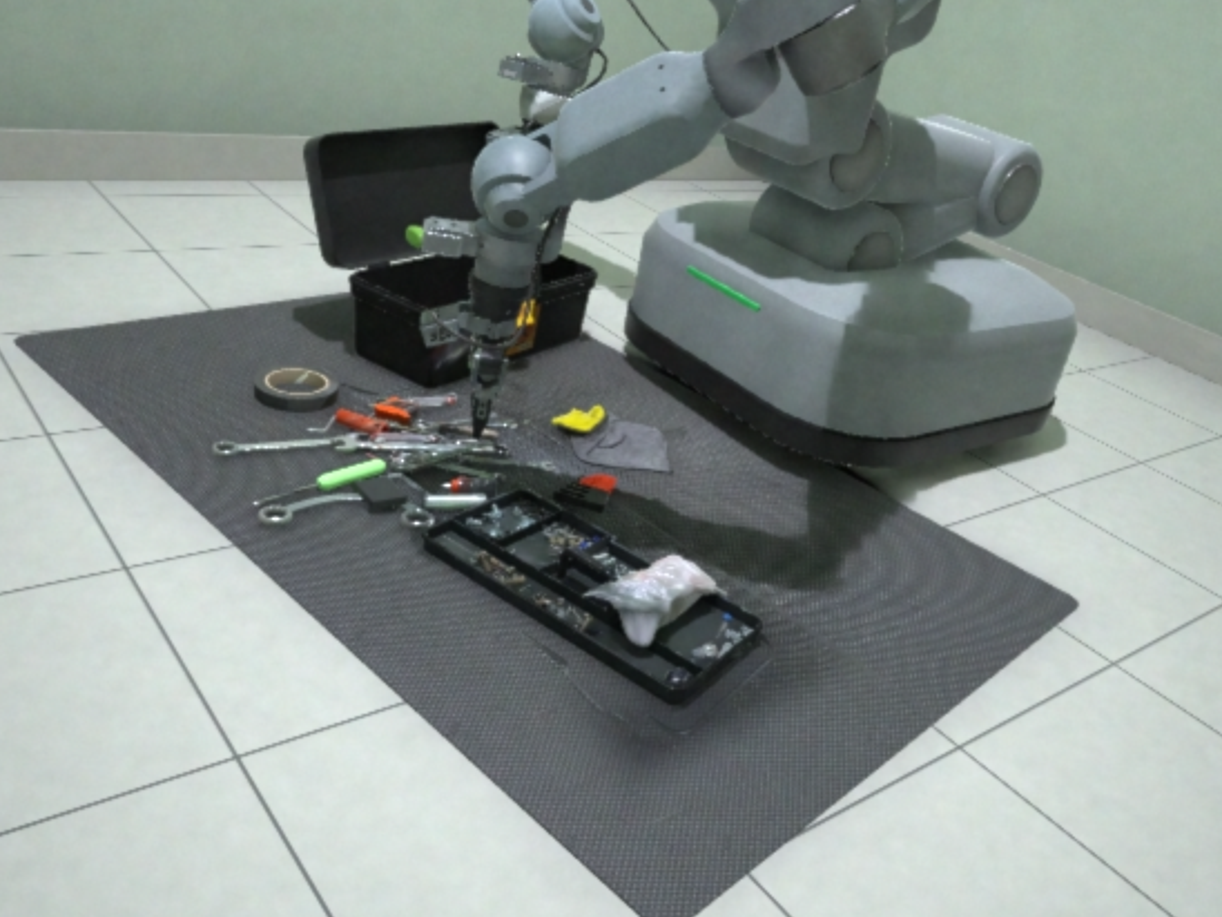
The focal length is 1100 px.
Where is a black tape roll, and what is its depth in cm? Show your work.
Location: (291, 402)
Edge pixels: (254, 388), (338, 388)
Span in pixels = 338 - 254 = 84 px
True span ~ 10.5 cm
Depth = focal length * true span / span in pixels = 1100 * 10.5 / 84 = 137.5 cm
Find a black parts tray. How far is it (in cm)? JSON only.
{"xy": [703, 652], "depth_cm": 113.1}
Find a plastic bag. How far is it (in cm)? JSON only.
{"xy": [650, 599], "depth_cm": 110.9}
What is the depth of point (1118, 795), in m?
1.07
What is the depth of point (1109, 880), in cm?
97.0
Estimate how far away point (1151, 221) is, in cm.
237.2
